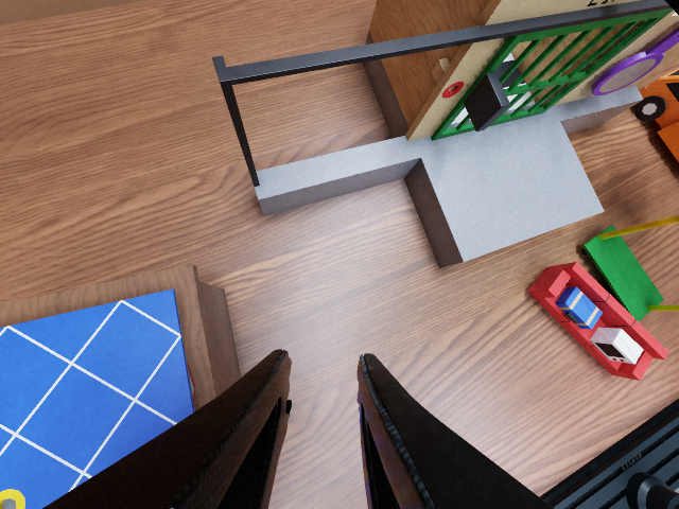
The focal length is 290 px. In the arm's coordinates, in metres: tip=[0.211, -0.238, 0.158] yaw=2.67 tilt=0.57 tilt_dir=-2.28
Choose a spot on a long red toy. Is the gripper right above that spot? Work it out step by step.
Long red toy: at (552, 291)
Where the gripper would land: (304, 328)
Gap right in the picture: about 0.283 m
Gap up in the picture: about 0.042 m
Picture right, in the arm's axes = (cos(yaw), sin(yaw)) = (cos(2.67), sin(2.67)) = (-0.891, 0.454)
Picture up, in the arm's axes = (-sin(yaw), cos(yaw)) = (-0.454, -0.891)
Move = gap right * picture right + gap up * picture up = 0.283 * (-0.891, 0.454) + 0.042 * (-0.454, -0.891) = (-0.271, 0.091) m
Target = tip + move = (0.211, -0.238) + (-0.271, 0.091) = (-0.060, -0.147) m
Length of the move = sqrt((-0.271)^2 + 0.091^2) = 0.286 m
Lined up (within 0.02 m)? 0.286 >= 0.02, so no
